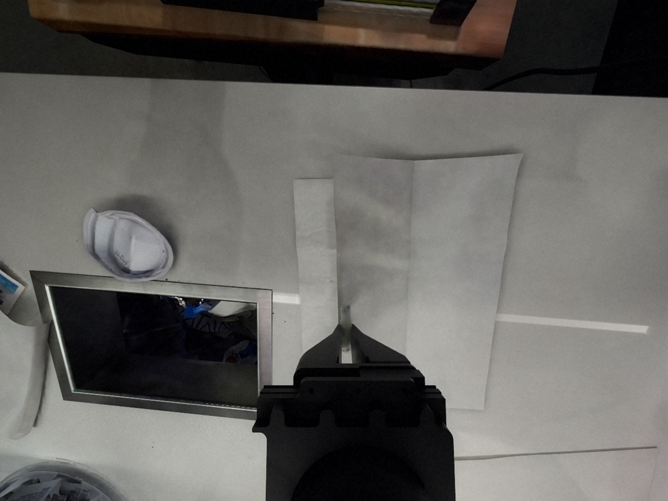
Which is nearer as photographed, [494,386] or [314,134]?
[314,134]

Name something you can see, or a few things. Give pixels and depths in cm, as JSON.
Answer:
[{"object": "white lid", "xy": [135, 239], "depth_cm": 23.3}, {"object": "power cord", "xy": [663, 60], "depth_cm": 26.8}]

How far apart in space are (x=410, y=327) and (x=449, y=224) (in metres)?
0.12

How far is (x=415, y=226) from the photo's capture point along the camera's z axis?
0.734 ft

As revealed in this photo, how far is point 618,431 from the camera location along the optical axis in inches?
10.71

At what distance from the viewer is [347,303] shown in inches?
7.41

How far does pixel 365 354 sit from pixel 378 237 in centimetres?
10.6

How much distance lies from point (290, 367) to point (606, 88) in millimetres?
1452

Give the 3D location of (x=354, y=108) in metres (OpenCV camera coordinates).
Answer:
(0.018, -0.131, 0.208)

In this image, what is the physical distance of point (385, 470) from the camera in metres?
0.08

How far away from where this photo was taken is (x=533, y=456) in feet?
0.94

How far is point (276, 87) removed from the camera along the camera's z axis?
0.21 meters

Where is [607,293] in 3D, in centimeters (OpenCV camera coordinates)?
(28.4, 4.5, 23.4)

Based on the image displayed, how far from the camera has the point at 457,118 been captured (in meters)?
0.20

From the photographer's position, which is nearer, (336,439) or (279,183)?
(336,439)

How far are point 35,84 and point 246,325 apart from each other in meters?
0.43

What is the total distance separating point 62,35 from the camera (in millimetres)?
972
